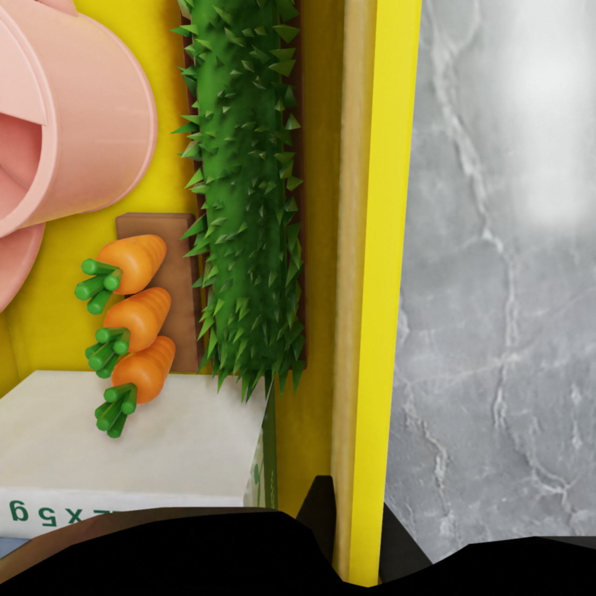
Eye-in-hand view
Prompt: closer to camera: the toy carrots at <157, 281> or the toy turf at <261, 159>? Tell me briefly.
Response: The closer one is the toy turf.

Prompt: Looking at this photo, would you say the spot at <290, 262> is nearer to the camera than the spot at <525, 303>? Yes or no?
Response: Yes

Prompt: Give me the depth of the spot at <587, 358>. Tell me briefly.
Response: About 183 millimetres.

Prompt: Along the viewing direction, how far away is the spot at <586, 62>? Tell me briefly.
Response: Depth: 147 millimetres.

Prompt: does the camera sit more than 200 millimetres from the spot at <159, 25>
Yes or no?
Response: No

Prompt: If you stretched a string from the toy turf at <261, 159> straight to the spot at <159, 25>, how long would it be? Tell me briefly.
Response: The distance is about 51 millimetres.

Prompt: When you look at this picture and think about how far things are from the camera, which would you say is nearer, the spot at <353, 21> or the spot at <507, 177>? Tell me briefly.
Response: The spot at <353, 21> is closer.

